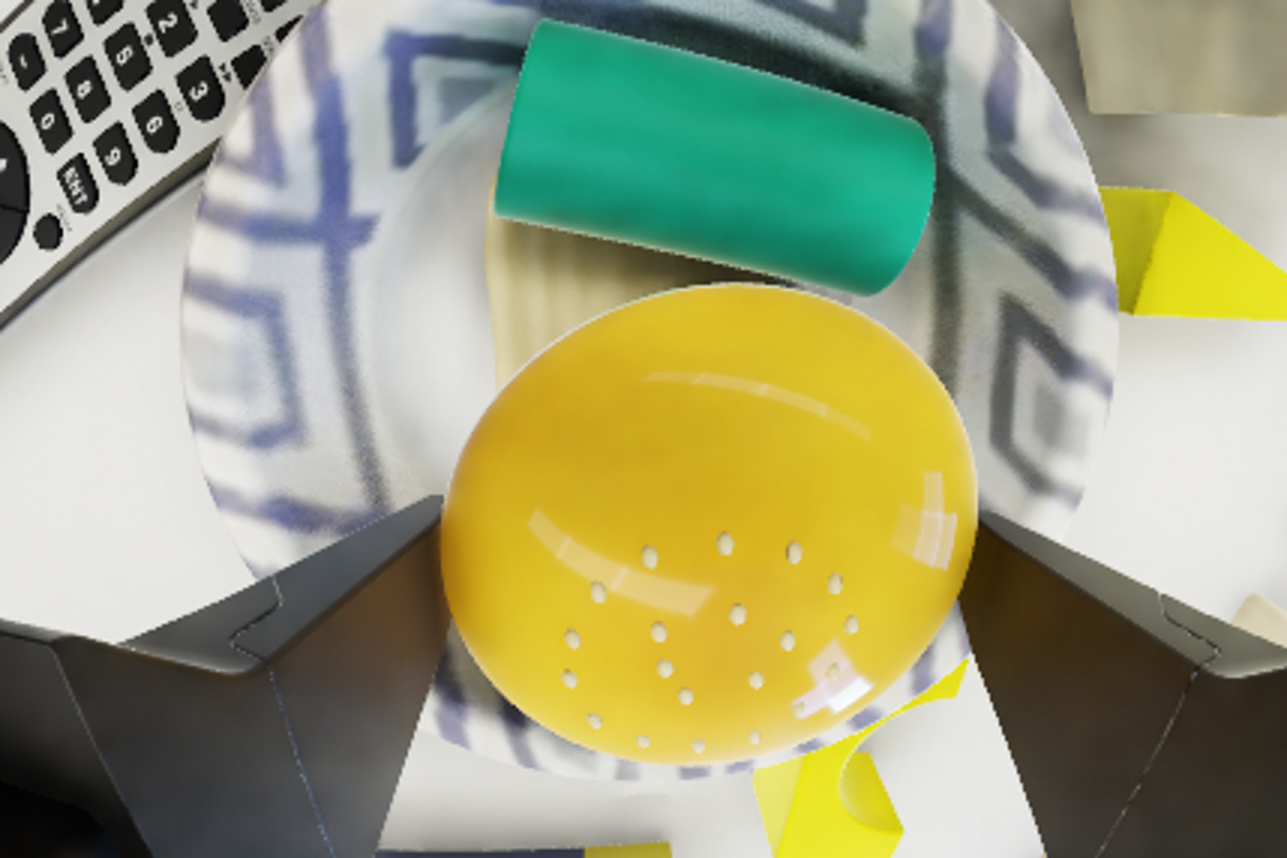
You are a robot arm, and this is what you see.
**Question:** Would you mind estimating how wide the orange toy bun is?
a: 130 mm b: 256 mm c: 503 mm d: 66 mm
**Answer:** d

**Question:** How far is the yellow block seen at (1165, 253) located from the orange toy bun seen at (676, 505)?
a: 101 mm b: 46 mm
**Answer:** a

